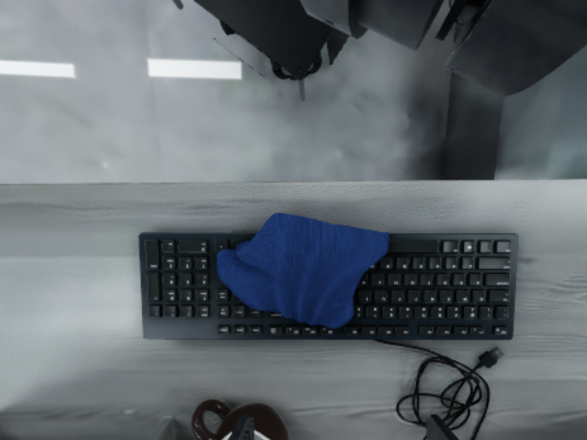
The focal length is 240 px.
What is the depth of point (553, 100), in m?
0.664
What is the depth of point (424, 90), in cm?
92.9
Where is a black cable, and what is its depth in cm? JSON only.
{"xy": [493, 356], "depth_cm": 32.5}
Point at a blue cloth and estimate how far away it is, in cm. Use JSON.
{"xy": [318, 279], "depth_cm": 27.5}
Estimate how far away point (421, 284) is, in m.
0.288
